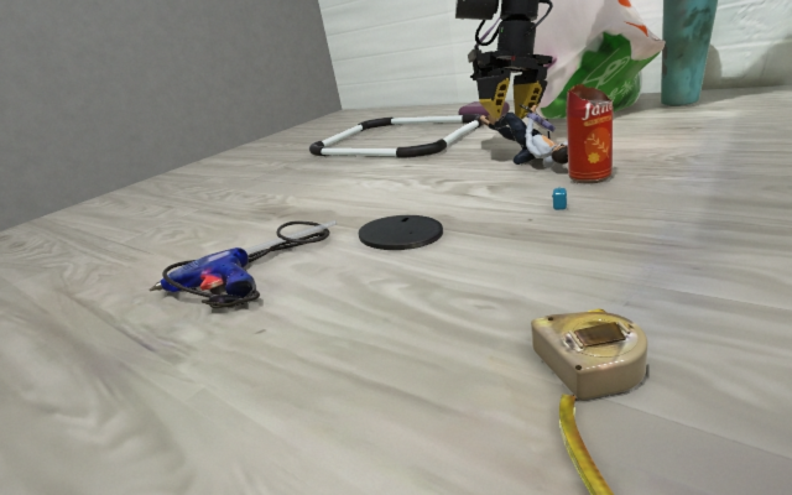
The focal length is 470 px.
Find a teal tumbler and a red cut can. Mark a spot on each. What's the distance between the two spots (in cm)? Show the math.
Teal tumbler: at (686, 67), depth ≈ 90.8 cm
Red cut can: at (581, 134), depth ≈ 63.1 cm
Difference across the image ≈ 36.5 cm
Depth difference = 90.8 − 63.1 = 27.7 cm
Total distance = √(difference across the image² + depth difference²) = √(36.5² + 27.7²) = 45.8 cm
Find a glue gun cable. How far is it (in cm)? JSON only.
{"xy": [219, 298], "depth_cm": 51.7}
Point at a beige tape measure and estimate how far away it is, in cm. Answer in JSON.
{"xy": [577, 345], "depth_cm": 32.6}
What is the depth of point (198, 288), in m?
0.581
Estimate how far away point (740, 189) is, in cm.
56.3
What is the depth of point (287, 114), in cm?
152.9
